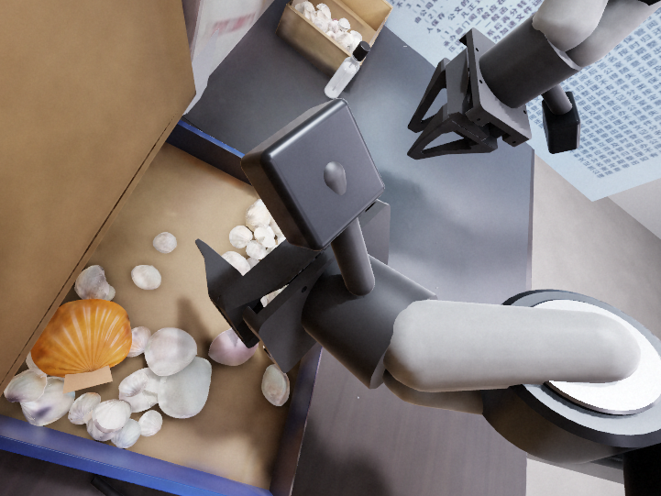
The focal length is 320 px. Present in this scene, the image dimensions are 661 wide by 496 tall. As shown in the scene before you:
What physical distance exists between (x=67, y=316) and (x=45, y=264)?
0.074m

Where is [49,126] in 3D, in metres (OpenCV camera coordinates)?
(-0.136, -0.059, 0.129)

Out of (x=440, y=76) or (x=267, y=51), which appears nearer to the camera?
(x=440, y=76)

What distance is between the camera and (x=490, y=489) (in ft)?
1.276

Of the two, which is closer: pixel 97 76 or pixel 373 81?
pixel 97 76

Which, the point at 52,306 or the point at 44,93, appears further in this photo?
the point at 52,306

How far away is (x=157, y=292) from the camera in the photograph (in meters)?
0.257

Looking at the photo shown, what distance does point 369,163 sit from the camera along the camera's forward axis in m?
0.124

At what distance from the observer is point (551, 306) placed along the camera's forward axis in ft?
0.485

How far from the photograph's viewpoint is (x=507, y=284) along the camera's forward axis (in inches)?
20.21

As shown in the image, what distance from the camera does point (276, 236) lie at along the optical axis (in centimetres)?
33.4

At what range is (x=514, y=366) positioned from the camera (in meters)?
0.131

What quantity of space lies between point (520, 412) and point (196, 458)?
0.227 m

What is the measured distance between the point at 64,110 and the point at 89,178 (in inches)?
1.75

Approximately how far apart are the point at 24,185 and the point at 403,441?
37.7 cm

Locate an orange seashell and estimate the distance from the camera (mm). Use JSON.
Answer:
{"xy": [78, 359], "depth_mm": 203}

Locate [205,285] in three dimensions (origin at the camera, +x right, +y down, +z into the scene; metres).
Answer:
(-0.118, 0.033, 0.281)

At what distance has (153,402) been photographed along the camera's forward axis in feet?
0.758
